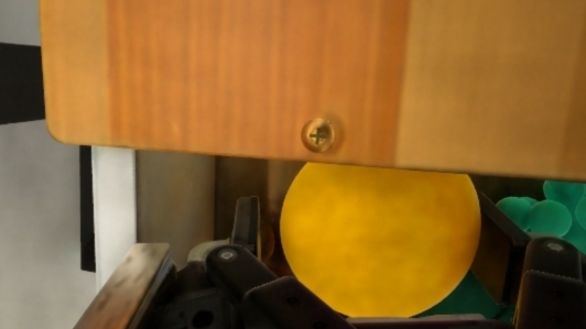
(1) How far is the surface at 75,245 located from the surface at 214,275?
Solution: 29.3 in
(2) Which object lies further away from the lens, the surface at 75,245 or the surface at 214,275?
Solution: The surface at 75,245
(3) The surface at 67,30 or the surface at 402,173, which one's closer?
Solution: The surface at 67,30
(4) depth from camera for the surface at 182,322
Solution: 4.4 in
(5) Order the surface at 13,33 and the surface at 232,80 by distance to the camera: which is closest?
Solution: The surface at 232,80
